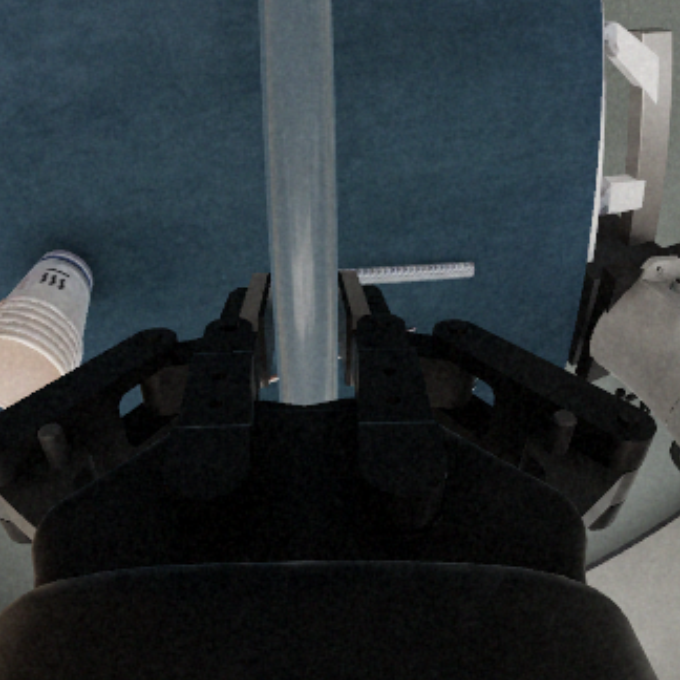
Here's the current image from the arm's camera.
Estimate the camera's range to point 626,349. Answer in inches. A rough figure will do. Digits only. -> 18
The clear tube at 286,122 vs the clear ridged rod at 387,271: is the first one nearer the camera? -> yes
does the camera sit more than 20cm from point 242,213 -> yes
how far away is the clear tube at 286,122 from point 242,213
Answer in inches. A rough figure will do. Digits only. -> 9
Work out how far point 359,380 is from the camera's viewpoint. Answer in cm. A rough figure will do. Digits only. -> 8
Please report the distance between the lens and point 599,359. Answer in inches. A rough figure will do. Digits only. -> 21
